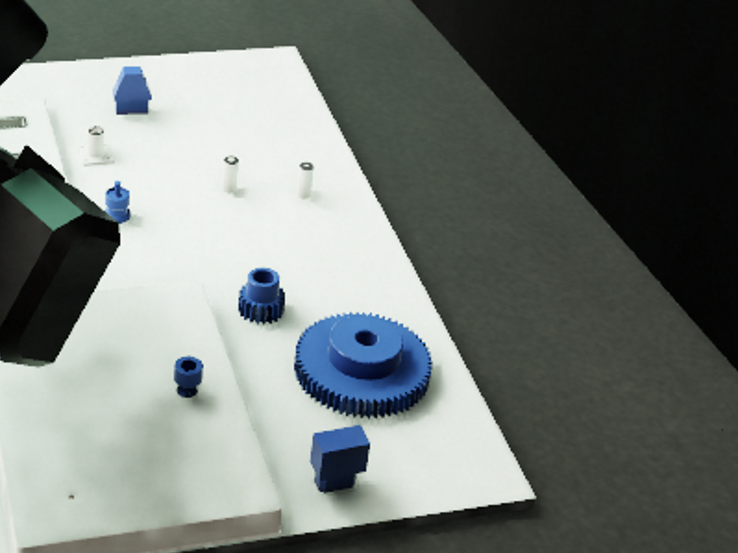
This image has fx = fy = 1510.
(1) Let me know the depth of the small blue gear located at (269, 294). (Unit: inches)
Solution: 27.9 in
(2) How far off is point (418, 254) from whoever took this picture? (Unit: inches)
Solution: 30.8 in
(3) How much farther away does point (287, 202) sit than point (455, 487)? (Unit: inches)
Solution: 5.9 in
